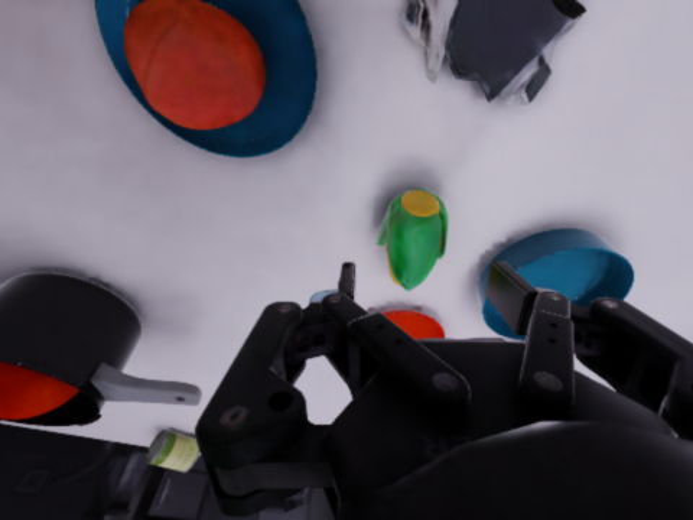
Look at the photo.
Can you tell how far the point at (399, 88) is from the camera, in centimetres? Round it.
Approx. 17 cm
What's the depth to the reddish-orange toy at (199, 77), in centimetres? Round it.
Approx. 13 cm
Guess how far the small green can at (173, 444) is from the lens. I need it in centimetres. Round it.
Approx. 49 cm
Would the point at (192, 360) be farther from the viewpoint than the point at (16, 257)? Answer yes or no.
Yes
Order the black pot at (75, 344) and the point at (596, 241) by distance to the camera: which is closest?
The point at (596, 241)
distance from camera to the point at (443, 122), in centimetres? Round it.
Approx. 18 cm
